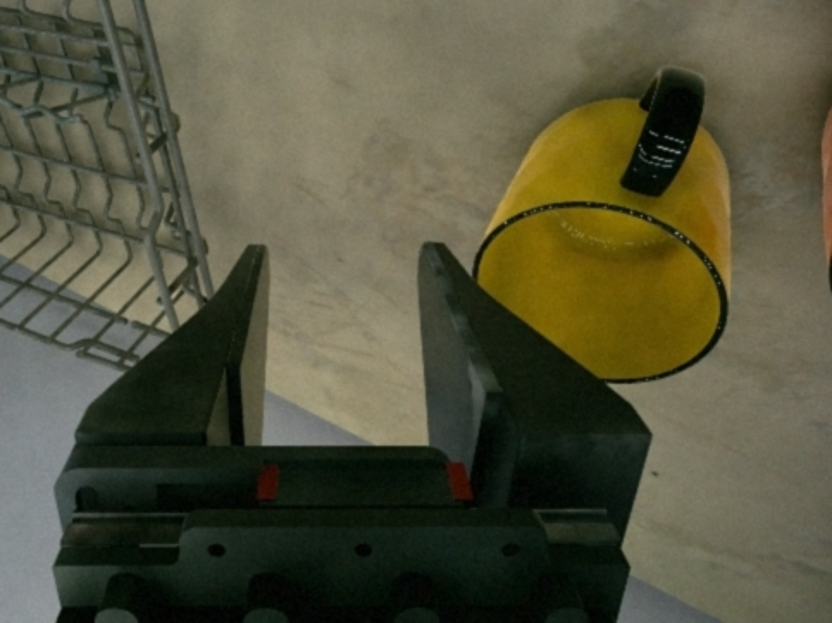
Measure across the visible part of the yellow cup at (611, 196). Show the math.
Real size ~ 9.5 cm
Opposite edges: (535, 139), (730, 287)
Size in the image = sqrt((730 - 535)**2 + (287 - 139)**2) = 245 px
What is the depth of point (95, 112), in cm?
44.2
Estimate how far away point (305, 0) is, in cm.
32.3
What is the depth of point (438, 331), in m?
0.154
